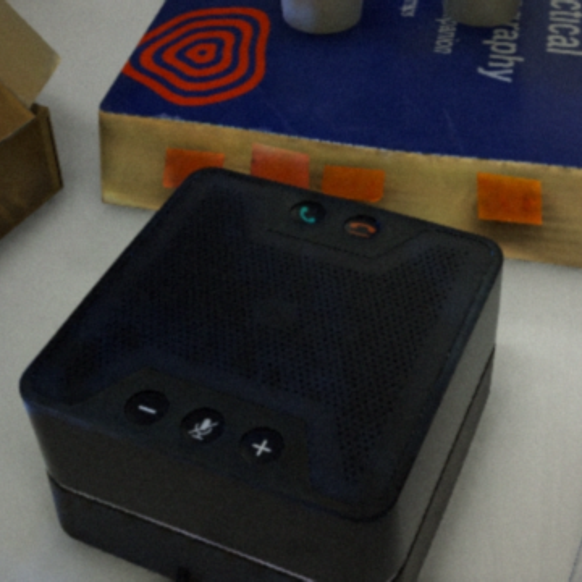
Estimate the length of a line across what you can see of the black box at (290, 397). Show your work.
Actual span ≈ 13.6 cm
Edges: (53, 335), (470, 444)
Apparent span = √((470 - 53)² + (444 - 335)²) = 431 px
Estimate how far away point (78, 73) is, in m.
0.54
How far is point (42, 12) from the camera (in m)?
0.58
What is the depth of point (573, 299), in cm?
41.3
